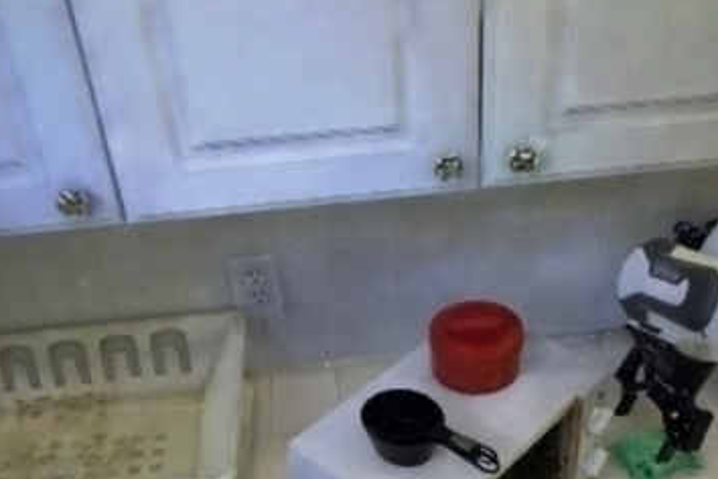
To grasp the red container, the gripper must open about 114 mm.
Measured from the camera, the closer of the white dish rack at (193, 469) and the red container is the red container.
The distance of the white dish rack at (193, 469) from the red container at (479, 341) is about 476 mm.
